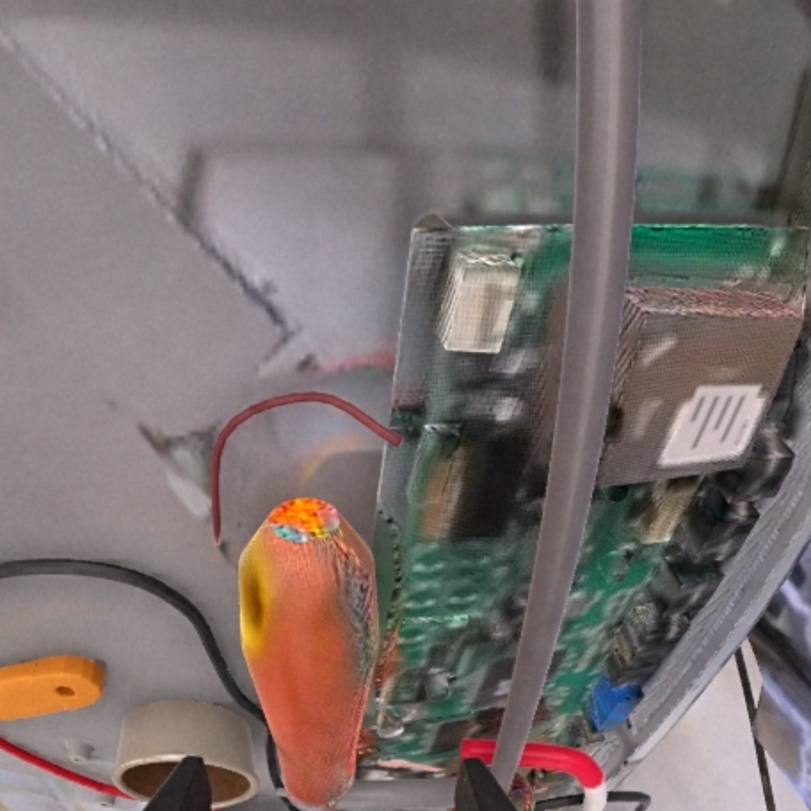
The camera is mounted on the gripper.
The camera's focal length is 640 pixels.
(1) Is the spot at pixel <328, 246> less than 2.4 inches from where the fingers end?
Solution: No.
